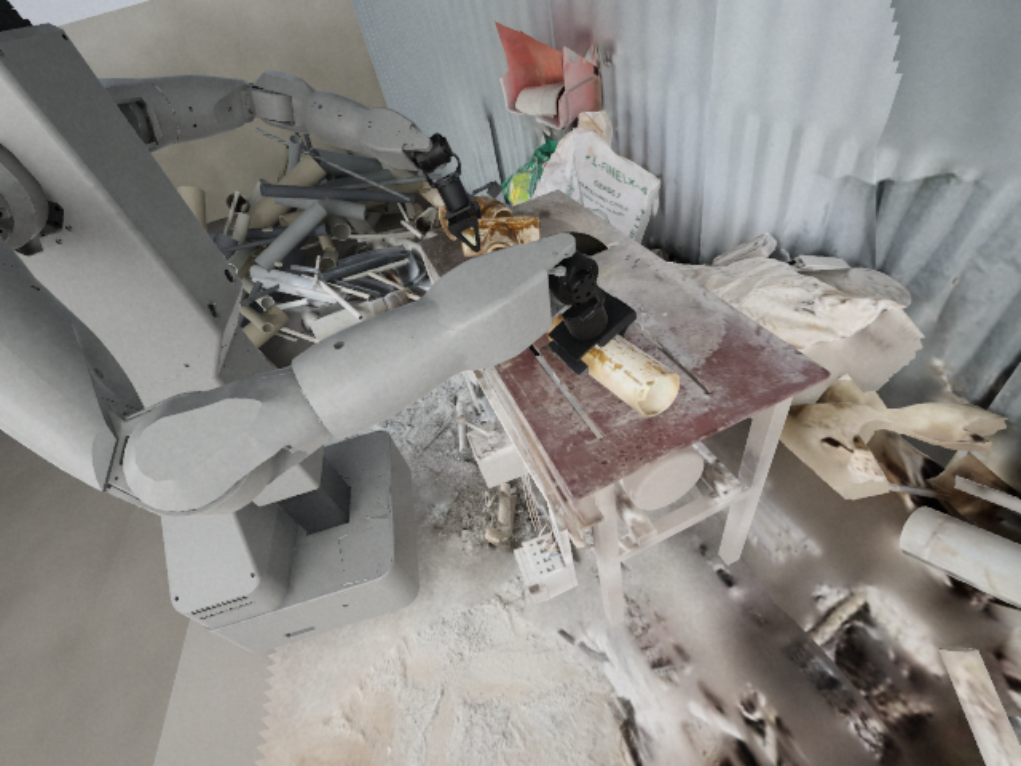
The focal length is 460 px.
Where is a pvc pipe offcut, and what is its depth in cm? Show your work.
Location: (962, 559)
Edge pixels: (956, 579), (980, 528)
Span in pixels = sqrt((980 - 956)^2 + (579 - 528)^2) = 56 px
Actual span: about 10.0 cm
Distance from the camera = focal length * actual span / span in pixels = 460 * 10.0 / 56 = 82.1 cm
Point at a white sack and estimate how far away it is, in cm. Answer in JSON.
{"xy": [626, 201], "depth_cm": 153.8}
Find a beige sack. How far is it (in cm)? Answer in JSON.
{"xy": [819, 431], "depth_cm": 96.1}
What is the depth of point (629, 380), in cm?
65.0
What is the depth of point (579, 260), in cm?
51.8
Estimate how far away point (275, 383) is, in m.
0.444
